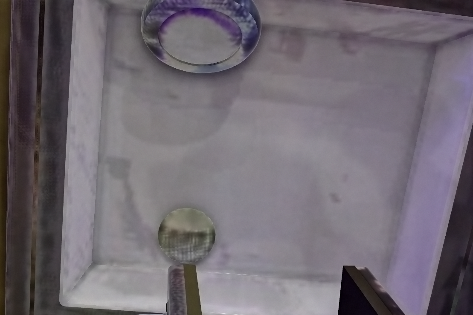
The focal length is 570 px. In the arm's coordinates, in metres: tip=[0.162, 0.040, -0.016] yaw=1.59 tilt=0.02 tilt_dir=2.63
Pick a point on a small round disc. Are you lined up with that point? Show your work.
Small round disc: at (195, 236)
Spot straight below the gripper: (245, 246)
Error right in the picture ≈ -0.019 m
Error up in the picture ≈ 0.004 m
Picture right, in the arm's axes = (cos(yaw), sin(yaw)) = (cos(1.59), sin(1.59)) = (-0.019, 1.000)
Picture up, in the arm's axes = (-sin(yaw), cos(yaw)) = (-1.000, -0.019)
Move = error right · picture right + error up · picture up = -0.019 · (-0.019, 1.000) + 0.004 · (-1.000, -0.019) = (-0.004, -0.019) m
Goal = tip + move = (0.162, 0.040) + (-0.004, -0.019) = (0.158, 0.021) m
Length of the move = √((-0.004)² + (-0.019)²) = 0.019 m
Lined up (within 0.02 m)? 0.019 < 0.02, so yes
